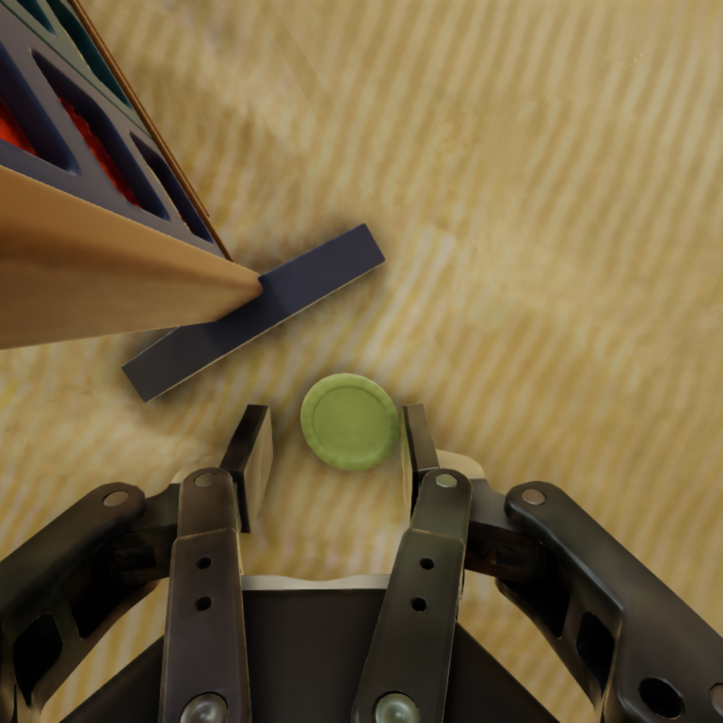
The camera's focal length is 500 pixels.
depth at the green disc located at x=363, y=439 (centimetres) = 16.6
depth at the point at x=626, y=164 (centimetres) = 16.0
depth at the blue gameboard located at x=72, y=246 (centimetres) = 4.1
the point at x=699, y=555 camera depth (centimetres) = 16.9
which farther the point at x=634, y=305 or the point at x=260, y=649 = point at x=634, y=305
